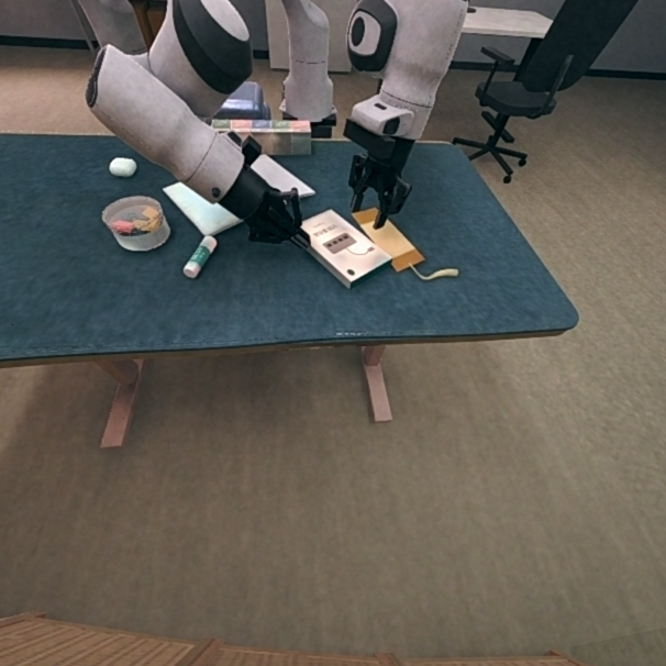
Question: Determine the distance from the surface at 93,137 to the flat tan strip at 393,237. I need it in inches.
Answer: around 34.1 inches

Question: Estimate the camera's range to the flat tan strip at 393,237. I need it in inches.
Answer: around 25.9 inches

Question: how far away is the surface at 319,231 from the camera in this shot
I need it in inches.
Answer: around 24.7 inches

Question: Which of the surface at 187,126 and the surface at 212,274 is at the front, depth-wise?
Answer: the surface at 187,126

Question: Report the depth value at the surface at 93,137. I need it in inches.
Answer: around 32.1 inches

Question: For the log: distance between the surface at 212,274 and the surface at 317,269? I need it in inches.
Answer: around 7.8 inches

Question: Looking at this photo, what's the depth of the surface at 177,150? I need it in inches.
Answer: around 15.0 inches

